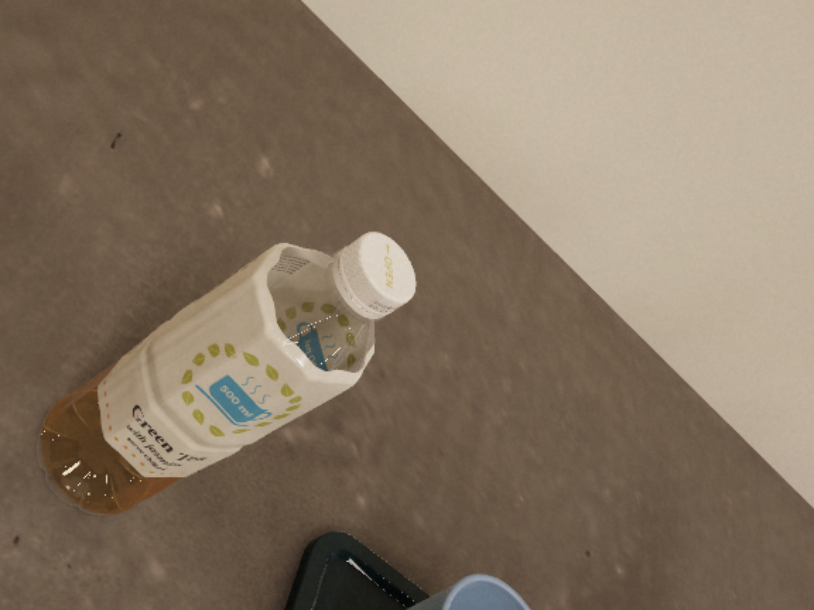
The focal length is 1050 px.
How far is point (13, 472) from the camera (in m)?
0.480
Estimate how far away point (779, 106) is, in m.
0.825
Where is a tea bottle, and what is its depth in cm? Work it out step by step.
Location: (113, 428)
Edge pixels: (164, 322), (246, 444)
Size in the image = √((246 − 164)² + (444 − 322)²) = 147 px
True size ≈ 6.2 cm
Distance from the camera = focal length × true size / size in the image = 1050 × 6.2 / 147 = 44.3 cm
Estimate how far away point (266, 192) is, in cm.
69.9
